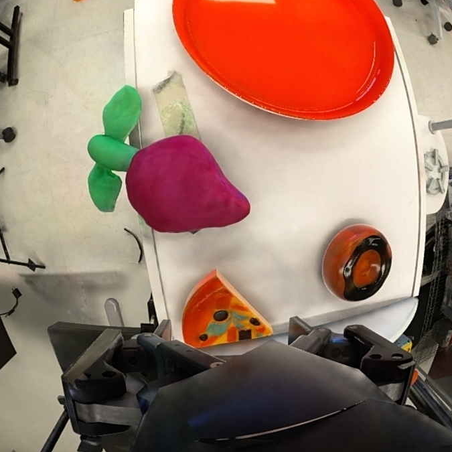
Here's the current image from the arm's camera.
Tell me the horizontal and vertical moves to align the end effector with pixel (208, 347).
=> Left: 16 mm; down: 21 mm.
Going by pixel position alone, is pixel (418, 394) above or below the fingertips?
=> Below.
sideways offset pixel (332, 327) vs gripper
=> Right: 91 mm.
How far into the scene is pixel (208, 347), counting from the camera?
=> 189 mm.
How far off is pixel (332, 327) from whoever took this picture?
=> 186 mm.
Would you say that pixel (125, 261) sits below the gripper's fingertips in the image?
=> No.
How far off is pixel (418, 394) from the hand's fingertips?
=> 402 mm.
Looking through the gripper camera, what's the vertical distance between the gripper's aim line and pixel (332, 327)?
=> Down: 9 mm.
